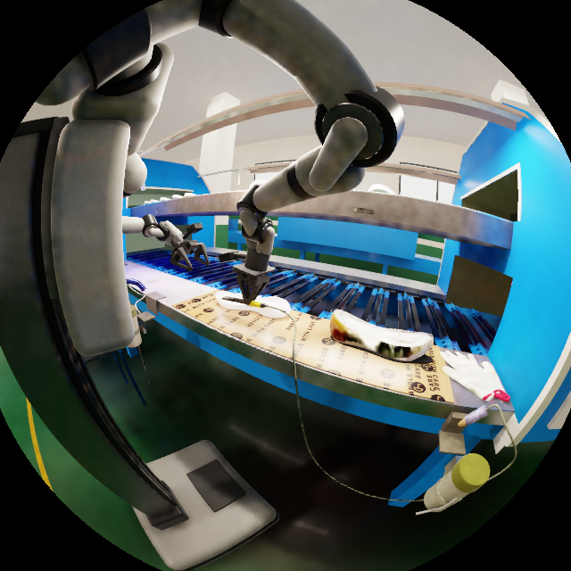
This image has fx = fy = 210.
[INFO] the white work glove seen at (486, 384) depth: 11.3 in.
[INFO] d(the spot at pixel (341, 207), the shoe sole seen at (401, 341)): 15.6 in.
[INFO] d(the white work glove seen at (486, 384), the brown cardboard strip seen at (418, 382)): 7.5 in.
